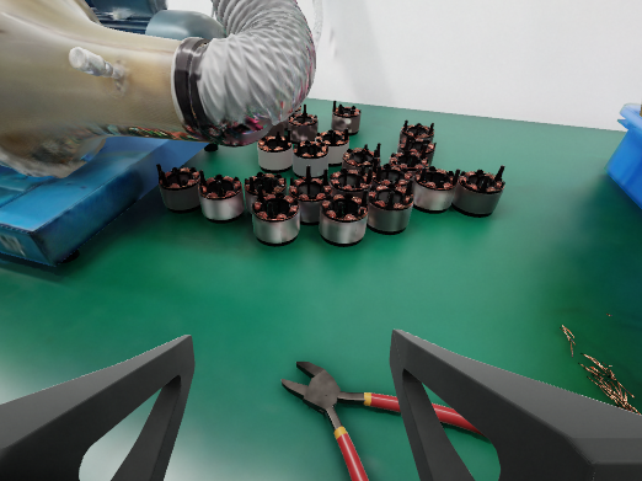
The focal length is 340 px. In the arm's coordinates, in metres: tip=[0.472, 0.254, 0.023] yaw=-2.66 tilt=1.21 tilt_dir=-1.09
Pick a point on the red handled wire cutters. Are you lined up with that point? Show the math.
Red handled wire cutters: pixel (327, 397)
Going straight down, the gripper lands at: (294, 465)
Gap right in the image ~ 0.021 m
Gap up in the image ~ 0.034 m
Image right, in the arm's axes = (cos(yaw), sin(yaw)) = (cos(-2.66), sin(-2.66)) = (-0.886, -0.463)
Image up, in the arm's axes = (-sin(yaw), cos(yaw)) = (0.463, -0.886)
Move = gap right * image right + gap up * image up = 0.021 * (-0.886, -0.463) + 0.034 * (0.463, -0.886) = (-0.003, -0.040) m
Target = tip + move = (0.472, 0.254) + (-0.003, -0.040) = (0.469, 0.214) m
Distance to move = sqrt((-0.003)**2 + (-0.040)**2) = 0.040 m
Lined up (within 0.02 m)? 0.040 >= 0.02, so no
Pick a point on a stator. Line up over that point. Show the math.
Stator: pixel (271, 223)
Going straight down, the gripper lands at: (294, 465)
Gap right in the image ~ -0.023 m
Gap up in the image ~ 0.197 m
Image right, in the arm's axes = (cos(yaw), sin(yaw)) = (cos(-2.66), sin(-2.66)) = (-0.886, -0.463)
Image up, in the arm's axes = (-sin(yaw), cos(yaw)) = (0.463, -0.886)
Move = gap right * image right + gap up * image up = -0.023 * (-0.886, -0.463) + 0.197 * (0.463, -0.886) = (0.112, -0.164) m
Target = tip + move = (0.472, 0.254) + (0.112, -0.164) = (0.584, 0.090) m
Distance to move = sqrt(0.112**2 + (-0.164)**2) = 0.199 m
Lined up already (within 0.02 m)? 0.199 >= 0.02, so no
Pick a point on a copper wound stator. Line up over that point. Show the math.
Copper wound stator: pixel (220, 194)
Going straight down, the gripper lands at: (294, 465)
Gap right in the image ~ -0.079 m
Gap up in the image ~ 0.240 m
Image right, in the arm's axes = (cos(yaw), sin(yaw)) = (cos(-2.66), sin(-2.66)) = (-0.886, -0.463)
Image up, in the arm's axes = (-sin(yaw), cos(yaw)) = (0.463, -0.886)
Move = gap right * image right + gap up * image up = -0.079 * (-0.886, -0.463) + 0.240 * (0.463, -0.886) = (0.181, -0.176) m
Target = tip + move = (0.472, 0.254) + (0.181, -0.176) = (0.653, 0.078) m
Distance to move = sqrt(0.181**2 + (-0.176)**2) = 0.252 m
Lined up already (within 0.02 m)? 0.252 >= 0.02, so no
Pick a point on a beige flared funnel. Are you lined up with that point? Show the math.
Beige flared funnel: pixel (32, 83)
Going straight down, the gripper lands at: (294, 465)
Gap right in the image ~ -0.206 m
Gap up in the image ~ 0.215 m
Image right, in the arm's axes = (cos(yaw), sin(yaw)) = (cos(-2.66), sin(-2.66)) = (-0.886, -0.463)
Image up, in the arm's axes = (-sin(yaw), cos(yaw)) = (0.463, -0.886)
Move = gap right * image right + gap up * image up = -0.206 * (-0.886, -0.463) + 0.215 * (0.463, -0.886) = (0.282, -0.095) m
Target = tip + move = (0.472, 0.254) + (0.282, -0.095) = (0.754, 0.159) m
Distance to move = sqrt(0.282**2 + (-0.095)**2) = 0.298 m
Lined up (within 0.02 m)? 0.298 >= 0.02, so no
